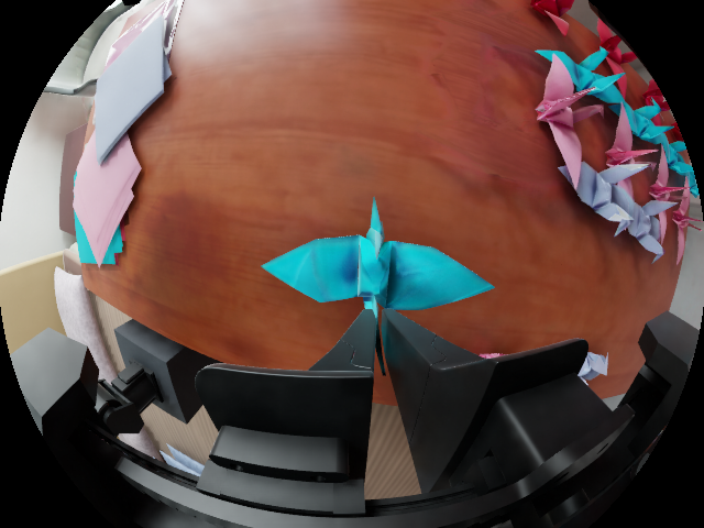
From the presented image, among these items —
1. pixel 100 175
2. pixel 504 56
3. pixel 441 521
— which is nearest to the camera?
pixel 441 521

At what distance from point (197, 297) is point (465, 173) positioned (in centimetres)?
26.1

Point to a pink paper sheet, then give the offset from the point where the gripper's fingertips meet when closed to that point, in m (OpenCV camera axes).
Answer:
[100,201], offset (-0.338, -0.106, 0.084)

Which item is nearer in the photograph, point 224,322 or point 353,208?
point 353,208

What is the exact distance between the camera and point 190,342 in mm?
222

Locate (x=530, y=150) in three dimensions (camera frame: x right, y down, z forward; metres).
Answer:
(0.144, -0.092, 0.144)

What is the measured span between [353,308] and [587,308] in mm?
246

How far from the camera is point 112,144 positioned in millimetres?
165

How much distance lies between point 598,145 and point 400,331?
0.879 feet

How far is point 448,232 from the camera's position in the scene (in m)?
0.169

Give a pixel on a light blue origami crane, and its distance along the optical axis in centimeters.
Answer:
(592,194), 13.3 centimeters

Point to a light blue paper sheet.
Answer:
(136, 96)

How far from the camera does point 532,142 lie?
0.142 meters

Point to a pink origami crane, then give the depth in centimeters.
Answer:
[552,107], 11.3 centimeters

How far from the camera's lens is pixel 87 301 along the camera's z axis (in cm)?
50.1

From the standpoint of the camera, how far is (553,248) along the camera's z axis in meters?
0.160

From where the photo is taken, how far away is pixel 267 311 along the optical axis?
0.655 feet

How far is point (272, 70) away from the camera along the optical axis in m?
0.151

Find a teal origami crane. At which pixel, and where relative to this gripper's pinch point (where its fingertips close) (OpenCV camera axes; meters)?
(398,263), offset (0.014, -0.025, 0.019)

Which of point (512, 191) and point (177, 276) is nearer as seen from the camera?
point (512, 191)

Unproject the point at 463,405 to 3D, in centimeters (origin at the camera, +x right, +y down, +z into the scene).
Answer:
(2.1, 2.7, 3.8)

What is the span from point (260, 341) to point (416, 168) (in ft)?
0.648
